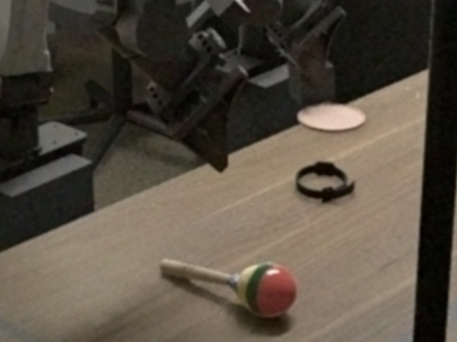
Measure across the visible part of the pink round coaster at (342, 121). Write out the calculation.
Real size ≈ 9.5 cm
Edge pixels: (298, 118), (365, 118)
Size in the image = 365 - 298 = 67 px
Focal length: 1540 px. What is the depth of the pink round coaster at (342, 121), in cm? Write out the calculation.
Depth = focal length · real size / size in the image = 1540 · 9.5 / 67 = 218.4 cm
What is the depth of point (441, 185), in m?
0.985
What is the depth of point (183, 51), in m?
1.609
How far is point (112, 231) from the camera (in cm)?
185.0
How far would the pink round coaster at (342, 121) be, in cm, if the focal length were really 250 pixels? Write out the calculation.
Depth = focal length · real size / size in the image = 250 · 9.5 / 67 = 35.4 cm
